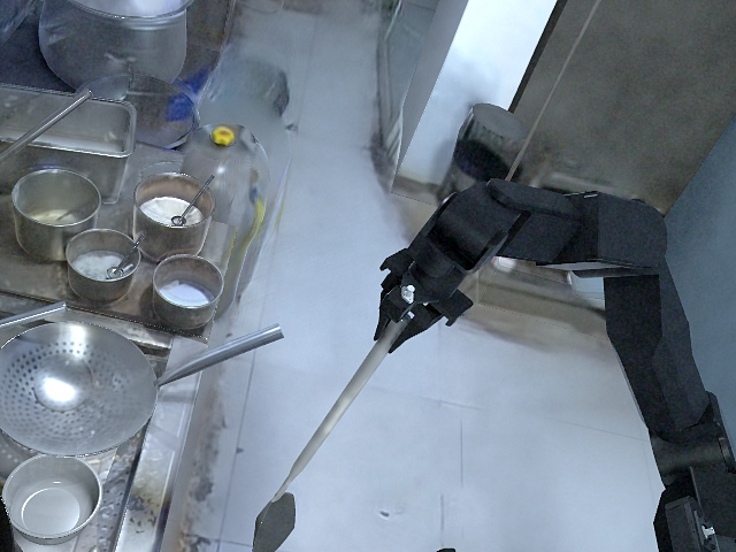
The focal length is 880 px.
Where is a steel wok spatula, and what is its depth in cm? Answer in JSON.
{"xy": [270, 531], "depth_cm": 124.9}
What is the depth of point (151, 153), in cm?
200.9
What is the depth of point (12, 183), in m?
1.785
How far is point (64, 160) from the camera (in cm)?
175.2
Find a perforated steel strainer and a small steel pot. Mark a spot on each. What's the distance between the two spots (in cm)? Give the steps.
Perforated steel strainer: pixel (74, 383), depth ≈ 156.7 cm
Small steel pot: pixel (90, 255), depth ≈ 171.7 cm
Difference in the image plane ≈ 23.1 cm
Depth difference = 171.7 - 156.7 = 15.0 cm
Distance = √(difference in the image plane² + depth difference²) = √(23.1² + 15.0²) = 27.5 cm
